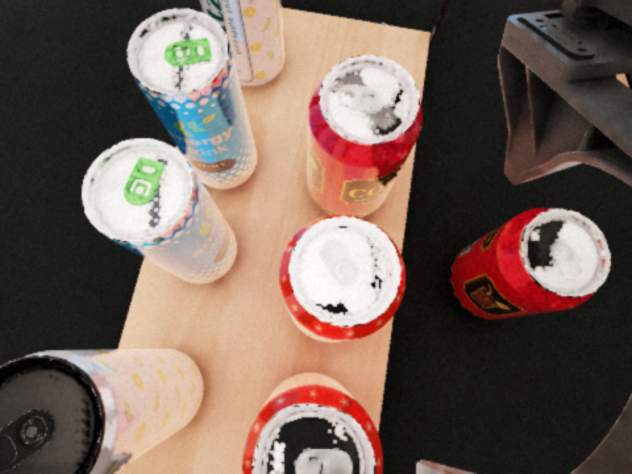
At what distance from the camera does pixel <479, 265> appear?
29.7 cm

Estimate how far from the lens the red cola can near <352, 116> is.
22.9 cm

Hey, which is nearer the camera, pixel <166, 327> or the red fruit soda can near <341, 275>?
the red fruit soda can near <341, 275>

